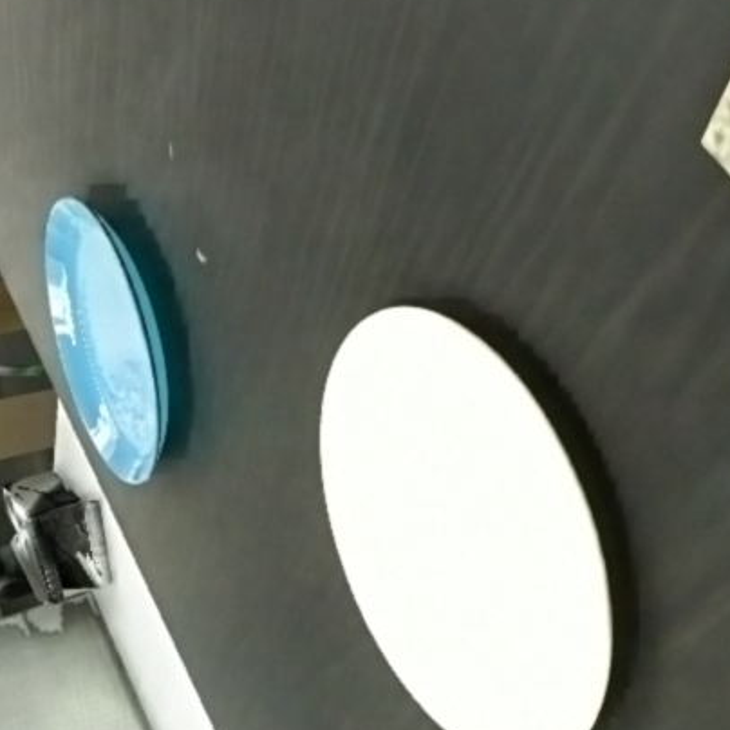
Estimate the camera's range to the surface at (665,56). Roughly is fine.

15cm

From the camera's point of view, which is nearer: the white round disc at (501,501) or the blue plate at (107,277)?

the white round disc

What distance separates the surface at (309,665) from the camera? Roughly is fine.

31cm

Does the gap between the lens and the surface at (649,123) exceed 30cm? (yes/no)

no

